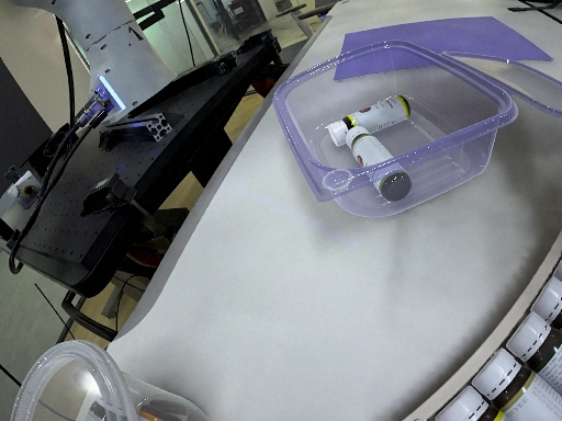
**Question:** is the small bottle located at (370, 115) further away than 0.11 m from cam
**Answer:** Yes.

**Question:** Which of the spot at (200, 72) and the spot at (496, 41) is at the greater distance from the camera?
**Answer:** spot at (200, 72)

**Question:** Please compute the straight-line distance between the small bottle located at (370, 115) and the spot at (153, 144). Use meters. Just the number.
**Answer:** 0.298

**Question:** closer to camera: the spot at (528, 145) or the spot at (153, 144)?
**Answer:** spot at (528, 145)

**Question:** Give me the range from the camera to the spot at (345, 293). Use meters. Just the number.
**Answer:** 0.167

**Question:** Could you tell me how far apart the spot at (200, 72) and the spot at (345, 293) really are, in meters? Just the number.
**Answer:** 0.531

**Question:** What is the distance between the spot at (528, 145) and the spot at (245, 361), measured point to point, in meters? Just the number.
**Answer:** 0.270

